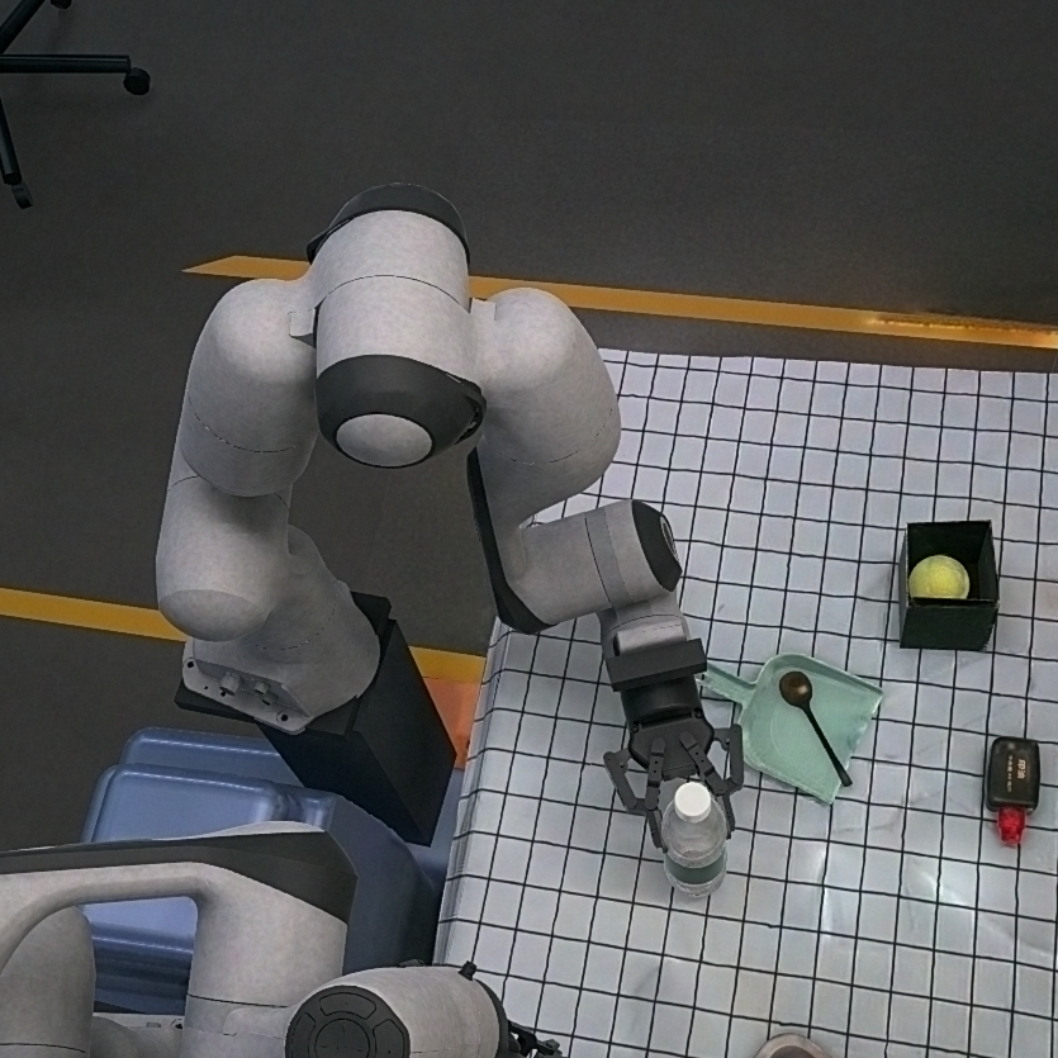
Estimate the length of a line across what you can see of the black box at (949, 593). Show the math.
Physical size: about 13.9 cm
Endpoints: (949, 521), (949, 650)
Size in pixels = 650 - 521 = 129 px
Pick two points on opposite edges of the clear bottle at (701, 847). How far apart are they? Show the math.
Physical size: about 5.5 cm
Endpoints: (669, 848), (725, 847)
Size in pixels = sqrt((725 - 669)^2 + (848 - 847)^2) = 56 px
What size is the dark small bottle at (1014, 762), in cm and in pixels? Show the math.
Physical size: about 7.2 cm
Endpoints: (1009, 806), (1017, 738)
Size in pixels = sqrt((1017 - 1009)^2 + (806 - 738)^2) = 68 px
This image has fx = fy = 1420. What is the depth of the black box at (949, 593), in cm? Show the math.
Distance = focal length * physical size / size in pixels = 1420 * 13.9 / 129 = 153.0 cm
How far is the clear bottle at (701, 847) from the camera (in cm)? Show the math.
Distance = focal length * physical size / size in pixels = 1420 * 5.5 / 56 = 139.5 cm
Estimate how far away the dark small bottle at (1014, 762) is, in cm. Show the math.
Distance = focal length * physical size / size in pixels = 1420 * 7.2 / 68 = 150.4 cm
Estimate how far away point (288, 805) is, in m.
1.535
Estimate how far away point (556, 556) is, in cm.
132.0
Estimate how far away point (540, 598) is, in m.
1.327
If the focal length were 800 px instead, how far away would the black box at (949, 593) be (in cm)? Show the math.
Distance = focal length * physical size / size in pixels = 800 * 13.9 / 129 = 86.2 cm
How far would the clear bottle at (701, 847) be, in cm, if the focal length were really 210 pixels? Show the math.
Distance = focal length * physical size / size in pixels = 210 * 5.5 / 56 = 20.6 cm
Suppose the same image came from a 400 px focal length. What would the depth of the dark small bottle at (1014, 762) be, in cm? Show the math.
Distance = focal length * physical size / size in pixels = 400 * 7.2 / 68 = 42.4 cm
